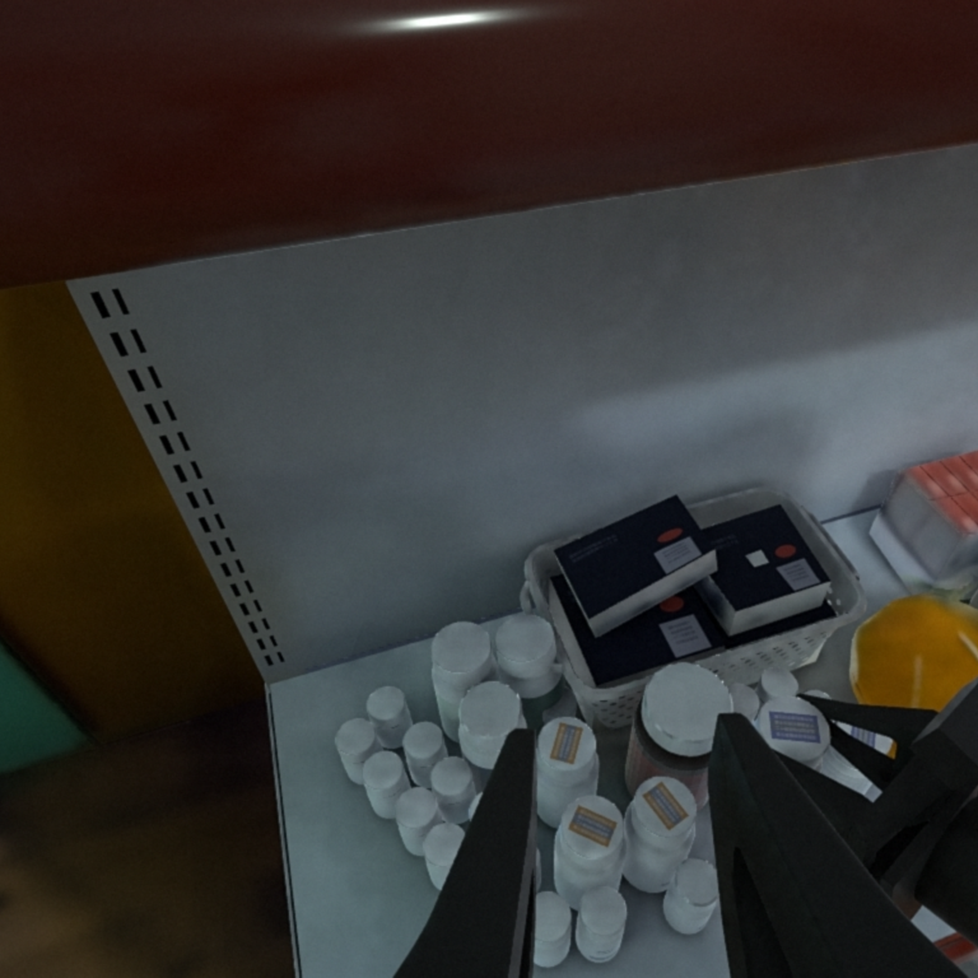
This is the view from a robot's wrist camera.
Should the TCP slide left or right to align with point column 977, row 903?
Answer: Right for point column 977, row 903.
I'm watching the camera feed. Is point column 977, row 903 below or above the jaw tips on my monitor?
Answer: Point column 977, row 903 appears below the jaw tips in the photo.
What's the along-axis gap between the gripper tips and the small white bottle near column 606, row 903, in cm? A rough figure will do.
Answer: 18 centimeters along the approach axis.
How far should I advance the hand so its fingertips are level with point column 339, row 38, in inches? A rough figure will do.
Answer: About 1 inch, forward only.
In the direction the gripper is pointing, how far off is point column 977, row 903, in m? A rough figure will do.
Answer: 0.11 meters ahead.
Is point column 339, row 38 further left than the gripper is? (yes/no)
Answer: yes
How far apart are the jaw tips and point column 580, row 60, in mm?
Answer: It measures 84 millimeters.
